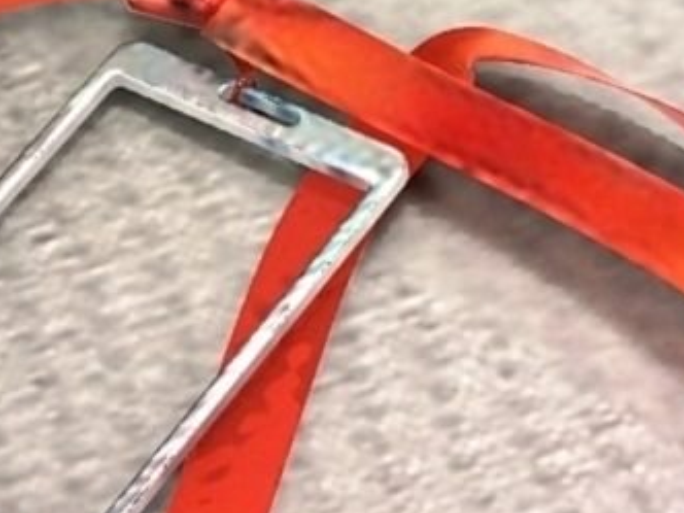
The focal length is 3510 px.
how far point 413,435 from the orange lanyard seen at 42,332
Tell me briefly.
Roughly 2.3 in.

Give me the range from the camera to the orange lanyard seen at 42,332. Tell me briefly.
Estimated at 20.9 in.

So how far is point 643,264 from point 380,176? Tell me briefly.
Just about 1.8 in.

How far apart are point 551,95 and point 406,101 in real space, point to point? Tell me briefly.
1.1 in

